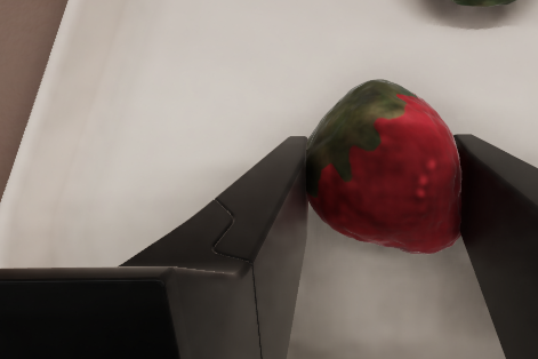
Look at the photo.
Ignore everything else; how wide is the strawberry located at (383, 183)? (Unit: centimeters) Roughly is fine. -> 3 cm
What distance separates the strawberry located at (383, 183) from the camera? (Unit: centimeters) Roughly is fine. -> 9 cm
